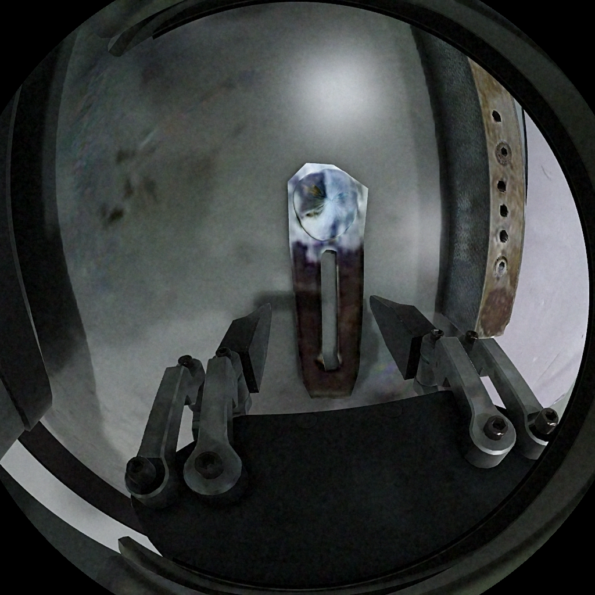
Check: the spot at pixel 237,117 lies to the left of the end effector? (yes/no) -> Yes.
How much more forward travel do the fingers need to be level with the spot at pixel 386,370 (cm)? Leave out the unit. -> 0.8
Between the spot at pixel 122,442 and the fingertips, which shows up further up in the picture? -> The fingertips.
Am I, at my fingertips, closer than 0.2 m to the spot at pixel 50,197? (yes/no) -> No.
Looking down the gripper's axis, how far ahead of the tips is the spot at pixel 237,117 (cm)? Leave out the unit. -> 1.0
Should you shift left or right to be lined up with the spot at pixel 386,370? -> right
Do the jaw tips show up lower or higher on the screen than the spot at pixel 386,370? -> Higher.
